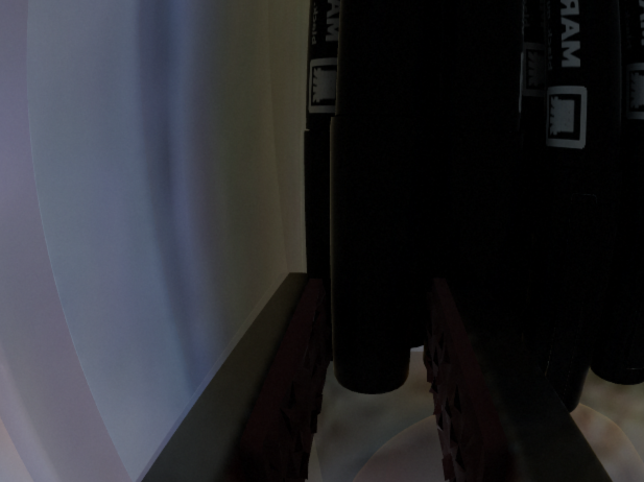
> What is the depth value of the black cylinder at (365, 191)? In centimetres, please.
6.1
> Looking at this photo, what's the depth of the black marker at (387, 74)? In centimetres, please.
5.7
> Work out how far the white plastic box at (140, 6) is from the camera's viewpoint. In centimetres, please.
2.5
